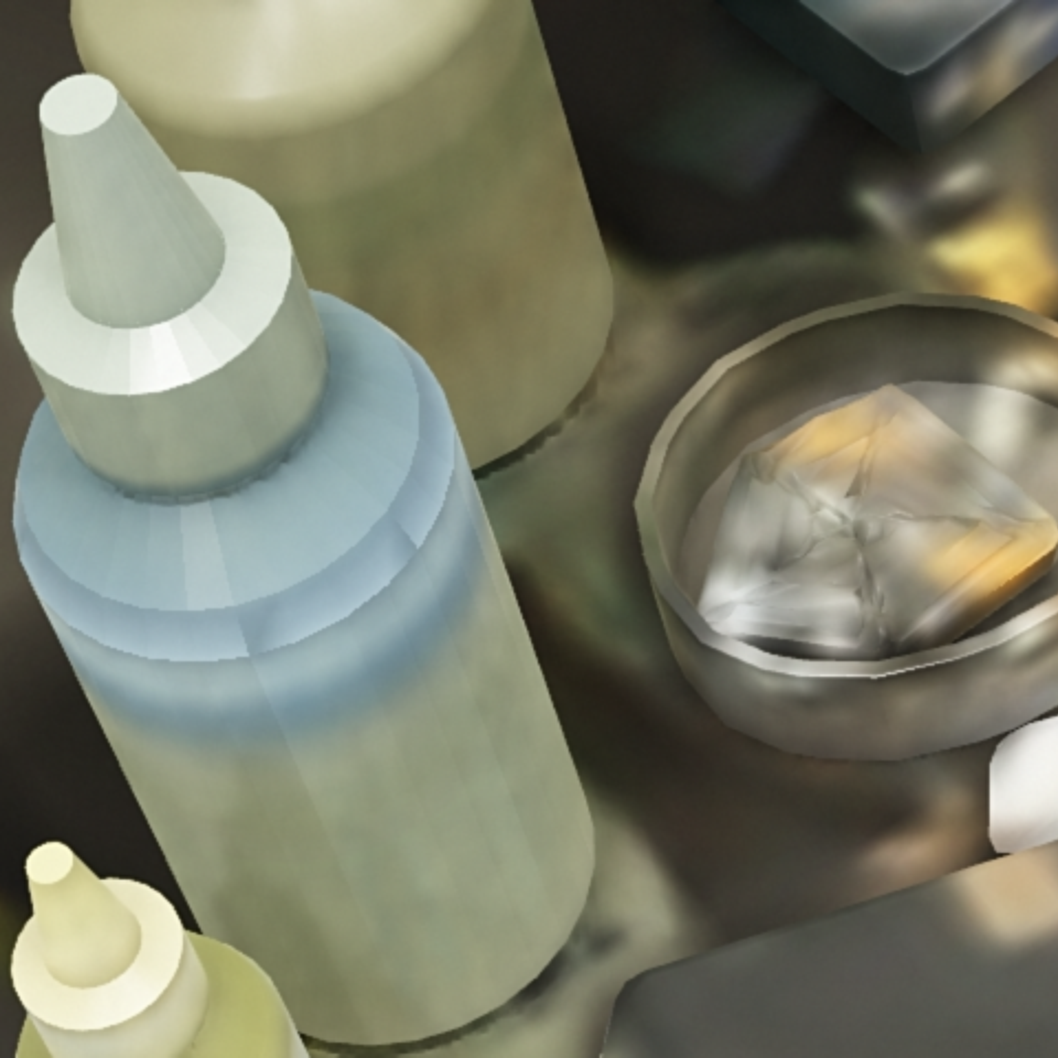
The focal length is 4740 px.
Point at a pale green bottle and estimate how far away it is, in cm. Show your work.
Position in the image: (347, 629)
Endpoints: (86, 692), (493, 531)
Span in the image = sqrt((493 - 86)^2 + (692 - 531)^2) = 438 px
Real span: about 6.4 cm
Distance from the camera = focal length * real span / span in the image = 4740 * 6.4 / 438 = 69.3 cm
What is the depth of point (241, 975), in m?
0.678
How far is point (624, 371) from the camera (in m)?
0.835
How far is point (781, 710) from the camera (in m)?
0.770
